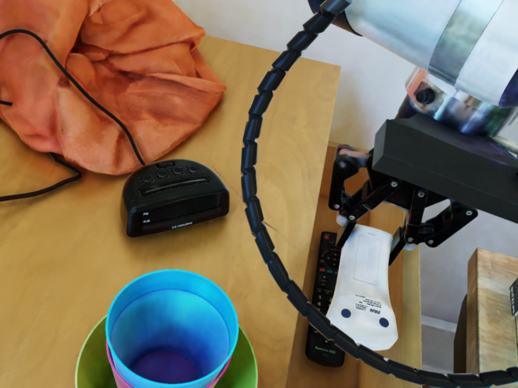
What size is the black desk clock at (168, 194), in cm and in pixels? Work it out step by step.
Actual size: about 9.8 cm
Edges: (119, 205), (223, 182)
Size in the image = sqrt((223 - 119)^2 + (205 - 182)^2) = 107 px
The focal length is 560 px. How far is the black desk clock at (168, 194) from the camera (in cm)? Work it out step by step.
Distance from the camera = focal length * actual size / size in the image = 560 * 9.8 / 107 = 51.3 cm
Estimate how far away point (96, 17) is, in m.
0.610
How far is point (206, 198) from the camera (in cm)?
52.1
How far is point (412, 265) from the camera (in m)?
0.607
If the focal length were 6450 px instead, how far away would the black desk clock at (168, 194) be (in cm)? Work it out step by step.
Distance from the camera = focal length * actual size / size in the image = 6450 * 9.8 / 107 = 590.7 cm
